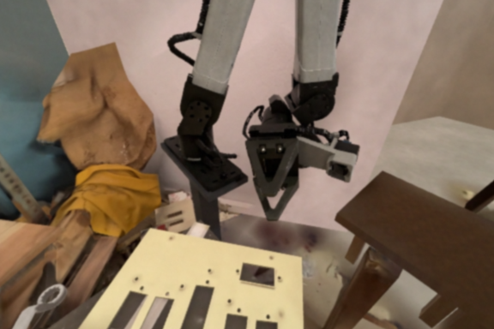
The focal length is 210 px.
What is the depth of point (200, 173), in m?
0.35
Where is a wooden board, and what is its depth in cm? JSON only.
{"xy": [13, 241], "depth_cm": 38.2}
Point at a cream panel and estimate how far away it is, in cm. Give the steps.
Pixel: (158, 273)
Endpoints: (112, 280), (302, 280)
Apparent size = 302 - 112 = 190 px
Real size ≈ 21.0 cm
Depth = focal length * real size / apparent size = 210 * 21.0 / 190 = 23.2 cm
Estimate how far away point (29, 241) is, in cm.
38.3
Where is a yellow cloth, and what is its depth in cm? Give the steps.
Pixel: (114, 196)
Endpoints: (101, 233), (113, 164)
Apparent size = sqrt((113 - 101)^2 + (233 - 164)^2) = 70 px
Real size ≈ 20.1 cm
Depth = focal length * real size / apparent size = 210 * 20.1 / 70 = 60.3 cm
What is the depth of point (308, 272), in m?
0.72
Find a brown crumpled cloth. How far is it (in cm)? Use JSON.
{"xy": [115, 131], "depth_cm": 68.6}
